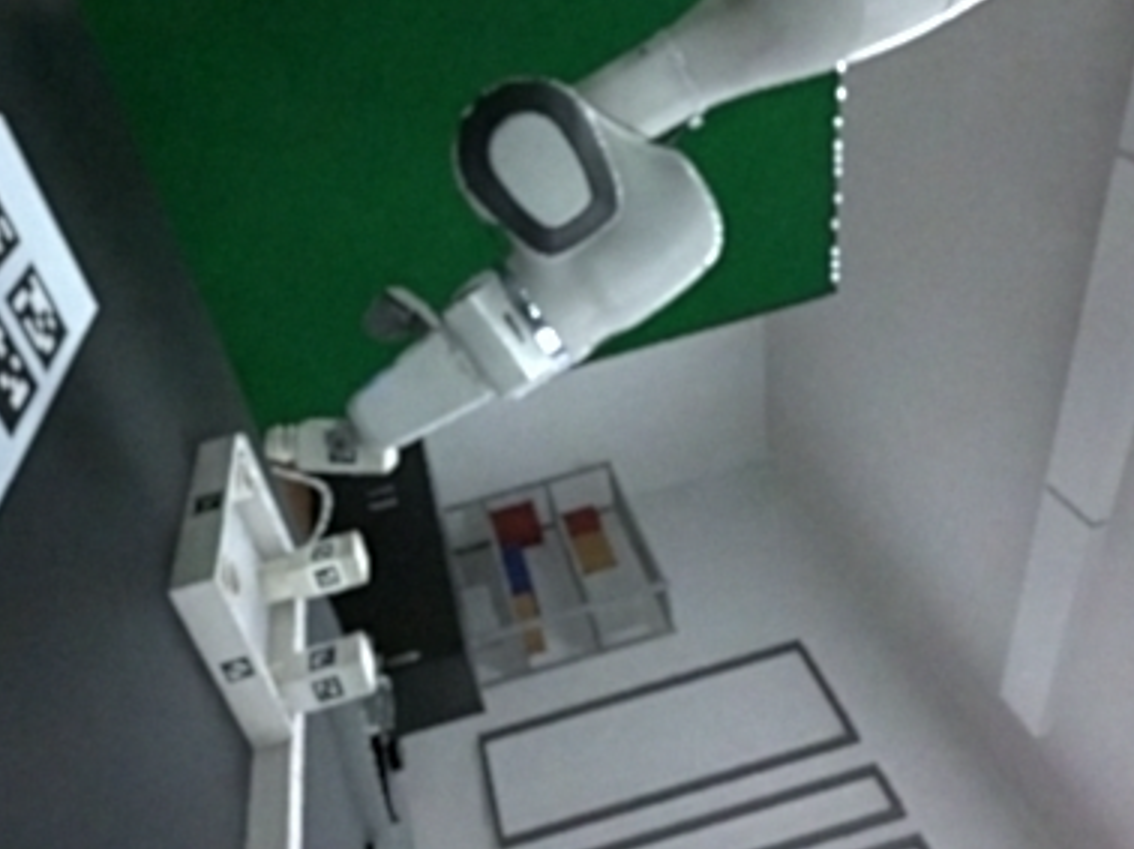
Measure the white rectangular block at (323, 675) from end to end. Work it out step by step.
Actual size: about 6.8 cm
Edge pixels: (279, 688), (371, 661)
Apparent size = sqrt((371 - 279)^2 + (688 - 661)^2) = 96 px
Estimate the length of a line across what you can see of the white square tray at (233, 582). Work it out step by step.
Actual size: about 19.5 cm
Edge pixels: (192, 486), (296, 730)
Apparent size = sqrt((296 - 192)^2 + (730 - 486)^2) = 265 px
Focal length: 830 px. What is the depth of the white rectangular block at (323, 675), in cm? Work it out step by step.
Distance from the camera = focal length * actual size / apparent size = 830 * 6.8 / 96 = 58.8 cm
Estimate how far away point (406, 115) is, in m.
1.018
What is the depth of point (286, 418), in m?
1.180
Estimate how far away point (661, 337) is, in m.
1.234
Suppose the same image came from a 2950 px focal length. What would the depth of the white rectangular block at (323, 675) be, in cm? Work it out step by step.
Distance from the camera = focal length * actual size / apparent size = 2950 * 6.8 / 96 = 209.0 cm
